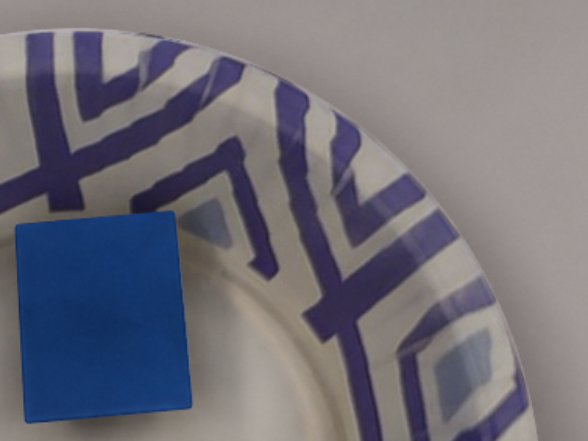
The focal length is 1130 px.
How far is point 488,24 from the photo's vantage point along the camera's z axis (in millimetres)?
242

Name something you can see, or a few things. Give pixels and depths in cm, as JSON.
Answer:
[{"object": "small blue block", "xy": [116, 354], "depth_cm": 19.6}]

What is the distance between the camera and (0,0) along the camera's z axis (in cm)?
23.3

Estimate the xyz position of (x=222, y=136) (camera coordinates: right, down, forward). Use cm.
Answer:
(-1.3, -1.5, 19.6)

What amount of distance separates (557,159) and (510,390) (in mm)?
69

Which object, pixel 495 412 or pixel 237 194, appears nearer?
pixel 495 412

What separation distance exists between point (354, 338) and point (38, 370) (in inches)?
2.23

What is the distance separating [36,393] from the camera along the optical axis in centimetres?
19.2

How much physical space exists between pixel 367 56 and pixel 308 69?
0.50 inches

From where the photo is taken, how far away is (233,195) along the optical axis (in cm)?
20.5

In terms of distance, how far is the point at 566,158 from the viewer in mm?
236

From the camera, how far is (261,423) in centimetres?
21.4

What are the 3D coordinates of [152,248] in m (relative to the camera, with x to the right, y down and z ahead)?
(-0.026, 0.005, 0.202)

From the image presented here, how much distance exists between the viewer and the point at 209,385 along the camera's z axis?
0.703ft

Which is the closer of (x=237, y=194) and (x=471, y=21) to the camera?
(x=237, y=194)

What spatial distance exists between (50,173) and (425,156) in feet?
0.251

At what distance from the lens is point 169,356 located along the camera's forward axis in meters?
0.196
